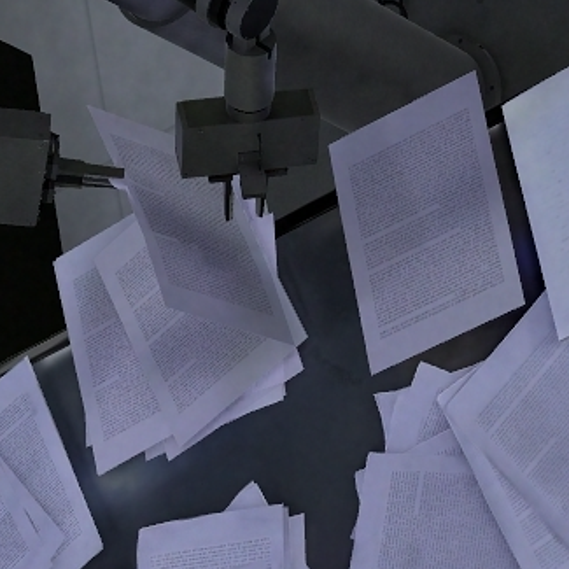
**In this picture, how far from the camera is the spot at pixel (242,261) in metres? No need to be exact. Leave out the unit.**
3.7

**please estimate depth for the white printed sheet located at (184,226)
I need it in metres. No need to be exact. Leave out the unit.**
3.6

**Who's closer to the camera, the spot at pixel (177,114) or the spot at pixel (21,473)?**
spot at pixel (177,114)

